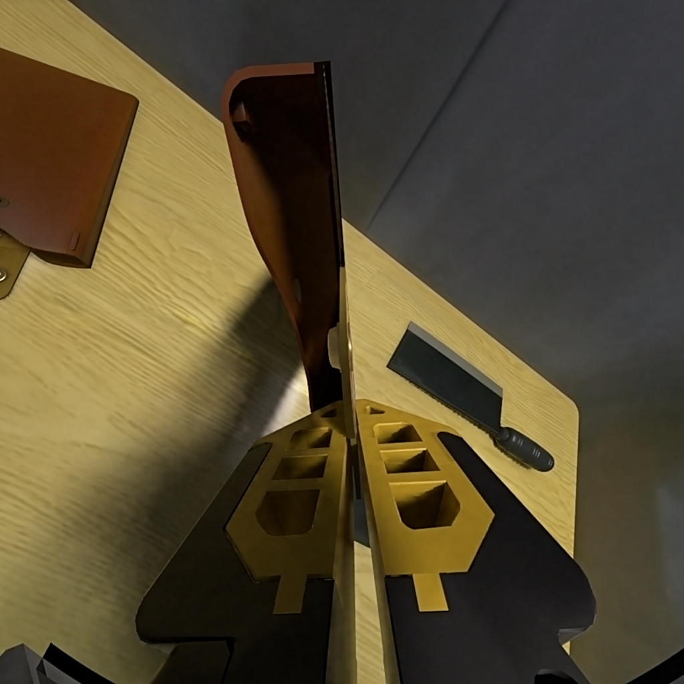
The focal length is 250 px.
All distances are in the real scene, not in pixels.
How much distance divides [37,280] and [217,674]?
32.9 centimetres

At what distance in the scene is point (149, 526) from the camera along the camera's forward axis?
20.1 cm

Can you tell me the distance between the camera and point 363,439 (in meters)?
0.07

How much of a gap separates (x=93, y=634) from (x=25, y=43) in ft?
1.85

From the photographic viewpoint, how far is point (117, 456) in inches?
8.09

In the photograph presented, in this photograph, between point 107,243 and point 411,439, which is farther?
point 107,243

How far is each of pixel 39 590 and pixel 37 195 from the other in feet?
1.00

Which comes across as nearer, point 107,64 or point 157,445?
point 157,445

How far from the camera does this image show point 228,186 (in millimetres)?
316

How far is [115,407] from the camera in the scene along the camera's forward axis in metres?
0.21

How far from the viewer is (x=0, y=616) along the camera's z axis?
163 mm

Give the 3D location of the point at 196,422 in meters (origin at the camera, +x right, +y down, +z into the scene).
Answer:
(-0.135, 0.074, 0.232)

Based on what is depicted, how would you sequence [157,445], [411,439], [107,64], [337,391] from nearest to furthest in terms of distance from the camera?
[411,439], [337,391], [157,445], [107,64]

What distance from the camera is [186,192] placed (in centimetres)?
29.3

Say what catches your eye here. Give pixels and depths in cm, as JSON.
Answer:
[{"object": "black cleaver", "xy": [455, 389], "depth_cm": 34.6}, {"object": "reddish-brown blade guard", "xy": [302, 266], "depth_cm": 12.4}]

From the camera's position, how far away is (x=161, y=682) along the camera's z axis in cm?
2.5

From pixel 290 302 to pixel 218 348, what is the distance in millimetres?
190

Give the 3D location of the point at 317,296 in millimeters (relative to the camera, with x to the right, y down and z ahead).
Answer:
(-16, -29, 162)
